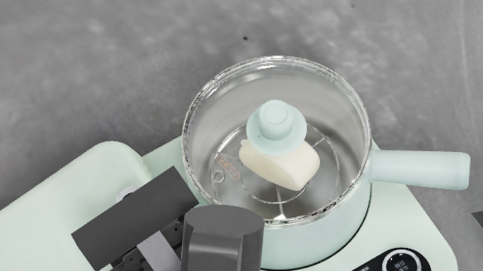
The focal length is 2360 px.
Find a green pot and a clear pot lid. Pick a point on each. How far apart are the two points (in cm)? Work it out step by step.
Green pot: at (392, 164), depth: about 196.3 cm
Clear pot lid: at (263, 116), depth: about 190.8 cm
Gap across the image: about 11.0 cm
Depth gap = 196.3 - 190.8 = 5.5 cm
Total distance = sqrt(gap across the image^2 + depth gap^2) = sqrt(11.0^2 + 5.5^2) = 12.3 cm
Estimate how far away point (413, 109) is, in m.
2.126
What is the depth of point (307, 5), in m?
2.175
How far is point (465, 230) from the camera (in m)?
2.072
